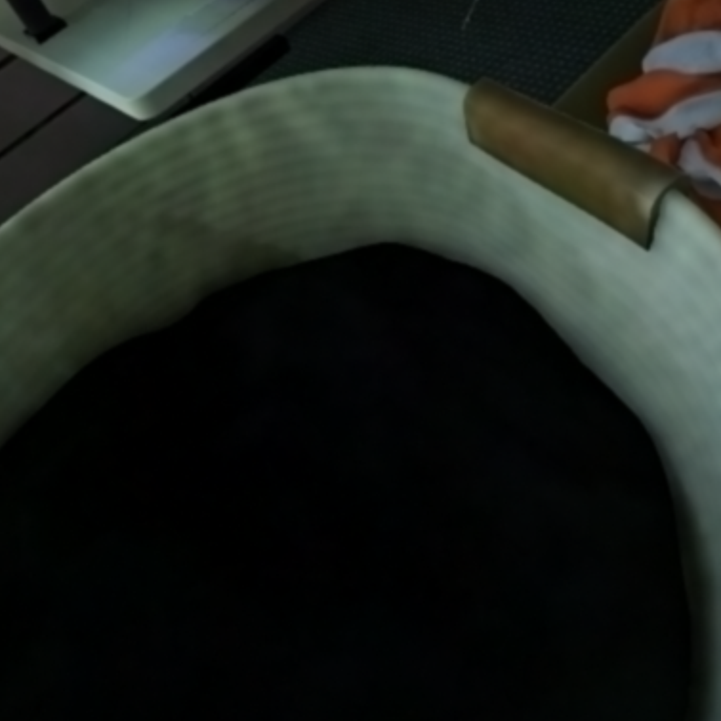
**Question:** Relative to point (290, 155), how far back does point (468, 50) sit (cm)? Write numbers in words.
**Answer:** one hundred thirty-three centimetres

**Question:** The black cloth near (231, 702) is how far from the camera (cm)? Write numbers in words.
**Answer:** twenty-four centimetres

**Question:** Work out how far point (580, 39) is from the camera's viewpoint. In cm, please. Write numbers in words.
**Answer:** one hundred sixty-two centimetres

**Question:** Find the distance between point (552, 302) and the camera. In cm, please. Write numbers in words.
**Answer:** thirty-nine centimetres

